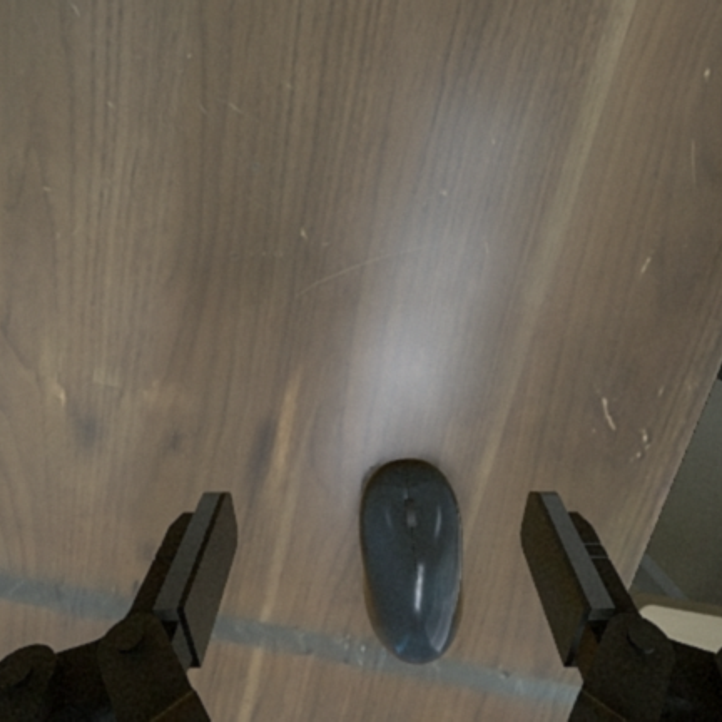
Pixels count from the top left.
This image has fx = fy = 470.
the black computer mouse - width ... 2.1 inches
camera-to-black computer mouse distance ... 9.6 inches
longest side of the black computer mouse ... 4.4 inches
